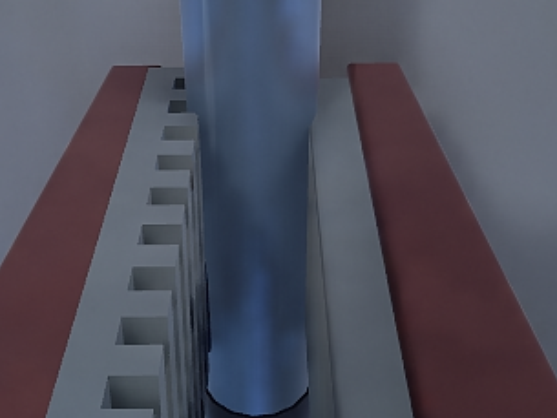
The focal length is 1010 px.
Where along the depth axis is the spot at x=172, y=110, counting from the camera? Spell it out.
sixty-five millimetres

How much distance separates the camera from the spot at x=515, y=203? Spell it out.
ninety-five millimetres

Not the pixel distance, the real one: how far is the spot at x=210, y=57 from the spot at x=556, y=223? Spell it out.
forty-eight millimetres

If you stretched a string from the spot at x=346, y=327 straight to the spot at x=515, y=203, how long would it be? Spell it out.
fifty-four millimetres

Camera-wise, the spot at x=525, y=185 or the spot at x=346, y=327, which is closer?
the spot at x=346, y=327

From where this photo was taken, how far away is the spot at x=210, y=57? Spell it out.
fifty-nine millimetres

